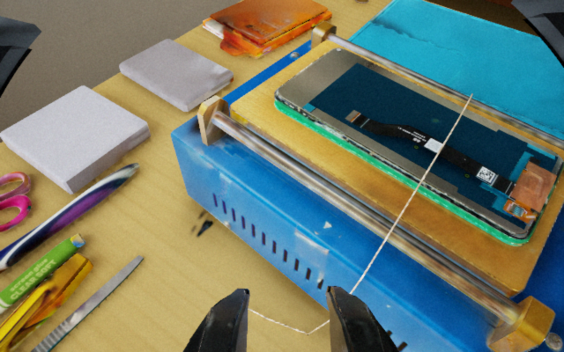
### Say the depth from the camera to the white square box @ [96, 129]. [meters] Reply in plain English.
Roughly 0.351 metres.

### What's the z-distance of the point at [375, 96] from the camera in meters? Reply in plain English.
0.244 metres from the camera.

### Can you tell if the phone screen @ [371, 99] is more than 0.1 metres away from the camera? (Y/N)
Y

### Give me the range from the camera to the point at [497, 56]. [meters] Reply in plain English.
Somewhere near 0.487 metres.

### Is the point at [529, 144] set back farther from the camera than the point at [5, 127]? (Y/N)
N

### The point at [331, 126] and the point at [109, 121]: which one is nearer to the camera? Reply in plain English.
The point at [331, 126].

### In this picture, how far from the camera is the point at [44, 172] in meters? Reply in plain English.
The depth is 0.330 metres.

